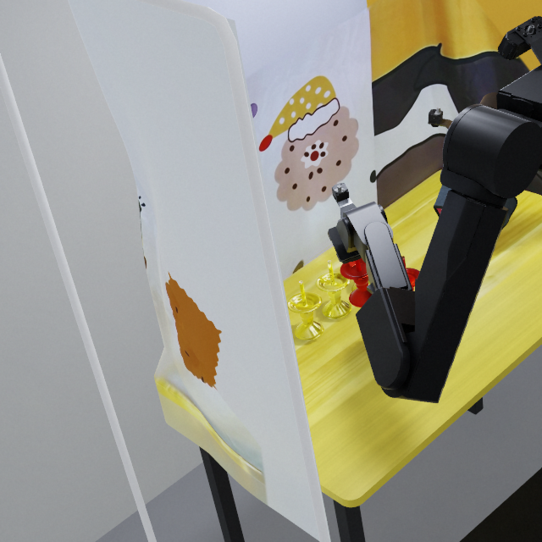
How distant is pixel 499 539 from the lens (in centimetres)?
240.2

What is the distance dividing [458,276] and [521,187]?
16.7cm

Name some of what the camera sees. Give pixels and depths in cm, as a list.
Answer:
- gold candle holder (308, 304): 227.3 cm

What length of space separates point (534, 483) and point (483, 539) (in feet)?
0.656

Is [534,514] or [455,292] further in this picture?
[534,514]

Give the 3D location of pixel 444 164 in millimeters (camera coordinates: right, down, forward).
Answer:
(267, -164, 1694)

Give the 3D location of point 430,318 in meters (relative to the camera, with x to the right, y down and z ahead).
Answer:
(0.244, 0.073, 1.684)

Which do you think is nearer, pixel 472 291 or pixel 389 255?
pixel 472 291

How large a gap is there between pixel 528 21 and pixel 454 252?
0.417m

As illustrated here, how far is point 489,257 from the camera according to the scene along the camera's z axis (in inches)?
66.30

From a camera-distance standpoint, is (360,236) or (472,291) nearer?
(472,291)

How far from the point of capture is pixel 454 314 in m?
1.694

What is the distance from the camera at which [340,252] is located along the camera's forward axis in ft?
6.621

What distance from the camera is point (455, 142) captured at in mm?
1660

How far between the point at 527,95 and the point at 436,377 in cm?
45.7

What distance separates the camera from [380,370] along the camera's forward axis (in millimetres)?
1740

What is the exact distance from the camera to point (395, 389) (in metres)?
1.733

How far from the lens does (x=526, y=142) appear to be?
5.395ft
